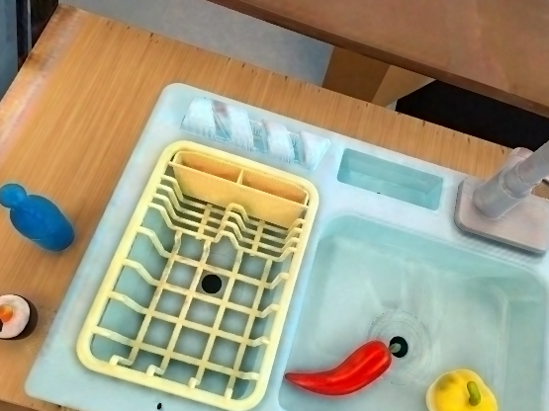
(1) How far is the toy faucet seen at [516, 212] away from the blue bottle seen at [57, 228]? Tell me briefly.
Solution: That's roughly 384 millimeters.
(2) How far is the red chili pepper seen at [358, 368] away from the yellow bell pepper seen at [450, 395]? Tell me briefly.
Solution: That's roughly 73 millimeters.
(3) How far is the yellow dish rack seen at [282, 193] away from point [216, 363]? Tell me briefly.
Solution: That's roughly 149 millimeters.
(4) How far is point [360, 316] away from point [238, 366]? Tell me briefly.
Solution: That's roughly 115 millimeters.
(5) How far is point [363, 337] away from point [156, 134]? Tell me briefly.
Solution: That's roughly 248 millimeters.
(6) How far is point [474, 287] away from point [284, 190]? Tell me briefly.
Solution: That's roughly 208 millimeters.
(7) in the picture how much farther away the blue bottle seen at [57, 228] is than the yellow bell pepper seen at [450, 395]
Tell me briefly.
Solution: 59 millimeters, approximately.
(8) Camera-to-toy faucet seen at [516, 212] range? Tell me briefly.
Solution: 391 millimeters.
